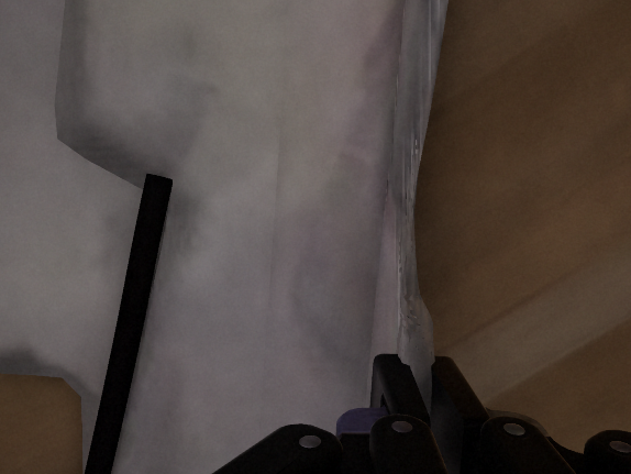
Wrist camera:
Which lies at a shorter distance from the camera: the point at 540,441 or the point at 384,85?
the point at 540,441

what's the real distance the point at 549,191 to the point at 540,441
0.124 m

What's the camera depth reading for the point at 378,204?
0.195 m

